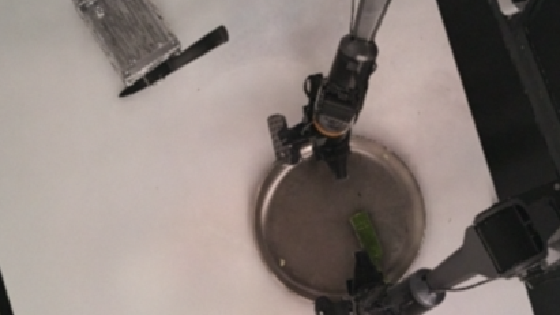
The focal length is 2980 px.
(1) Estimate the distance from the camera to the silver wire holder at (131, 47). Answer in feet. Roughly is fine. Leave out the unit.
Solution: 15
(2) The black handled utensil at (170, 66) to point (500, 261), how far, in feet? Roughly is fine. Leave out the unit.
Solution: 2
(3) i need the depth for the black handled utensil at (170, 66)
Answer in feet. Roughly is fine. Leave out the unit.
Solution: 15
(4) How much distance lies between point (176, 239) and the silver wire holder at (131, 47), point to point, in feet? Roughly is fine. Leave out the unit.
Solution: 1
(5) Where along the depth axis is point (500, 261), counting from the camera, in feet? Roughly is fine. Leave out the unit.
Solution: 13
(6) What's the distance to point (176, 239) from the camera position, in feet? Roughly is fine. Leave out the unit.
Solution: 15
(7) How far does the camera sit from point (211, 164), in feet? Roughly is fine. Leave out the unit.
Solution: 15
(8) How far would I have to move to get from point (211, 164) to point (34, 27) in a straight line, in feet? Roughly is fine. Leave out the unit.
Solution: 1
